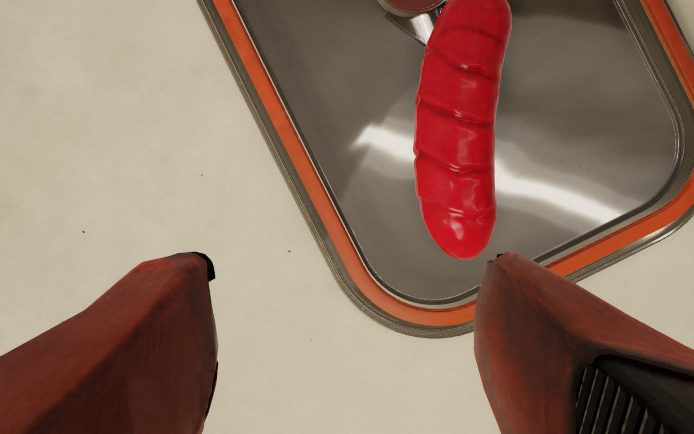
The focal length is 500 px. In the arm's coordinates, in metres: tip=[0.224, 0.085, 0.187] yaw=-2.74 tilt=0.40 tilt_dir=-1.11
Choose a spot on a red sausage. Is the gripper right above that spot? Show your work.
Red sausage: at (466, 36)
Going straight down, the gripper lands at: (354, 259)
Offset right in the picture ≈ 0.037 m
Offset up in the picture ≈ 0.074 m
Picture right, in the arm's axes = (cos(yaw), sin(yaw)) = (cos(-2.74), sin(-2.74)) = (-0.920, -0.391)
Picture up, in the arm's axes = (-sin(yaw), cos(yaw)) = (0.391, -0.920)
Move = offset right × picture right + offset up × picture up = 0.037 × (-0.920, -0.391) + 0.074 × (0.391, -0.920) = (-0.005, -0.083) m
Goal = tip + move = (0.224, 0.085) + (-0.005, -0.083) = (0.219, 0.002) m
Distance to move = √((-0.005)² + (-0.083)²) = 0.083 m
Lined up (within 0.02 m)? 0.083 ≥ 0.02, so no
